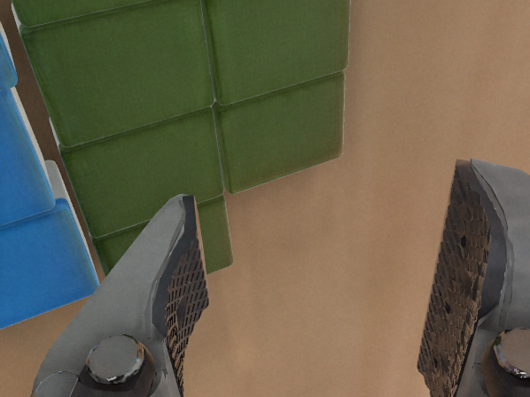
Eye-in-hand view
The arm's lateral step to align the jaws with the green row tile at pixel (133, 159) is 0.044 m to the left.
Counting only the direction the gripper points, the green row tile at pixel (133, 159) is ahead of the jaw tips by 0.008 m.
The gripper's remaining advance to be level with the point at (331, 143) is 0.035 m.
